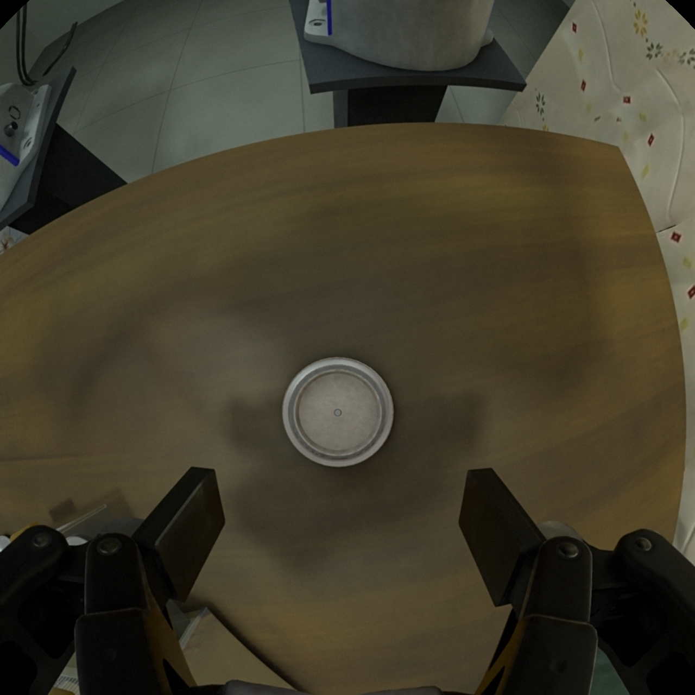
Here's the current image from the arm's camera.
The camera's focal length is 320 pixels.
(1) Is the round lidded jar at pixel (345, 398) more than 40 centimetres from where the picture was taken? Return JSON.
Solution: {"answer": false}
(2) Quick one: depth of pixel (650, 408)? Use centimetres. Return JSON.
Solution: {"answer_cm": 19.0}
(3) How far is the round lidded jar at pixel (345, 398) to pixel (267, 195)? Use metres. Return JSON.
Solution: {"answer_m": 0.140}
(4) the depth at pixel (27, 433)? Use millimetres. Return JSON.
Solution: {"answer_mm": 185}
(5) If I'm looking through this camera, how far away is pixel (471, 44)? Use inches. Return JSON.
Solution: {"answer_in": 6.9}
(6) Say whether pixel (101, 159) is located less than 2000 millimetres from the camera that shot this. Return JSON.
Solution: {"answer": true}
